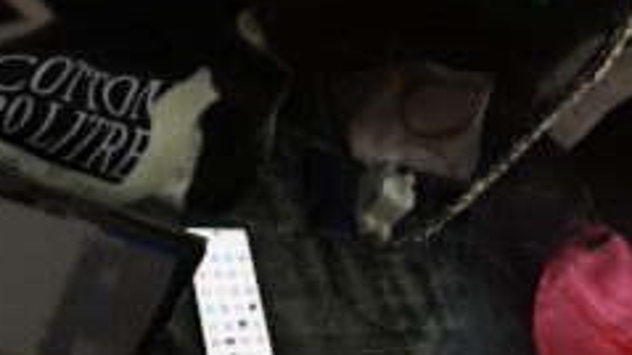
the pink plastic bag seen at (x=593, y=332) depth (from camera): 0.926 m.
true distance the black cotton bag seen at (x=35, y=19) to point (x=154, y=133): 0.148 m.
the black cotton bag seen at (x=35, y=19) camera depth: 0.650 m.
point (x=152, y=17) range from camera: 0.685 m.
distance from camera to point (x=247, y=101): 0.726 m.
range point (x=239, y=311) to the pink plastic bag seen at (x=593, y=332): 0.510 m.
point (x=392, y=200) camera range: 0.867 m.
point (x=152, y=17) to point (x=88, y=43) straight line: 0.063 m.
